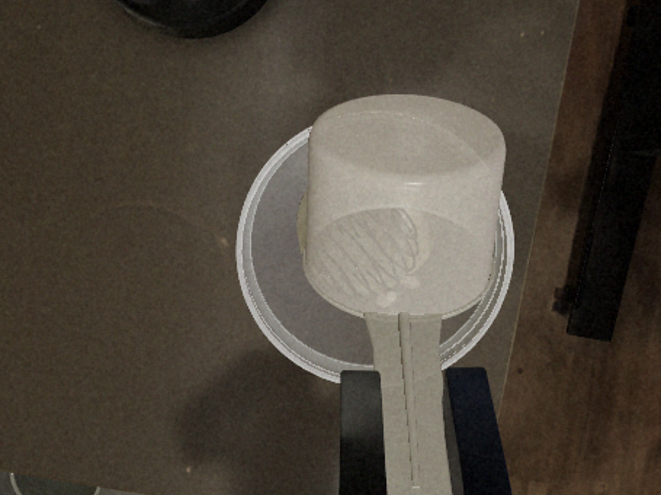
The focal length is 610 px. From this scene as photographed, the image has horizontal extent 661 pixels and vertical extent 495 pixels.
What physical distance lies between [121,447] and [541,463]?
1.161 metres

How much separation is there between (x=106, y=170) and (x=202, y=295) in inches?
3.29

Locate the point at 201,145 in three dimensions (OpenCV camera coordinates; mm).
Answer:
(-68, -54, 323)

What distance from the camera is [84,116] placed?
0.324 m

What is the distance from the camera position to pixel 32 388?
0.343 metres

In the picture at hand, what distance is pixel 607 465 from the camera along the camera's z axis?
1286 millimetres

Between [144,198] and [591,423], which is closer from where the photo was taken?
[144,198]

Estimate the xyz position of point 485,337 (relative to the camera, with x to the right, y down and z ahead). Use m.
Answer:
(0.084, 0.049, 0.327)

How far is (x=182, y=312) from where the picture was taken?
334mm

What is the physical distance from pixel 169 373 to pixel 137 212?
0.090 meters

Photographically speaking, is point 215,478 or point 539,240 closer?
point 215,478

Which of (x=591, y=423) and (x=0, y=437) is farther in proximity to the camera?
(x=591, y=423)

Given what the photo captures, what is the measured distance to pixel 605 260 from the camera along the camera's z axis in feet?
3.701

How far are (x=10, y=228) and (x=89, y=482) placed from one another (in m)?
0.148

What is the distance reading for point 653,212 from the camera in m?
1.222

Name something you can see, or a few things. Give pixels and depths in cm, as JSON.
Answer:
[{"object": "white plastic scoop", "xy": [365, 206], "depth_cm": 12.4}]

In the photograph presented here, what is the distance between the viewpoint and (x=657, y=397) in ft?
4.147

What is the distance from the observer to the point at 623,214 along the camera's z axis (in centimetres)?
110.8
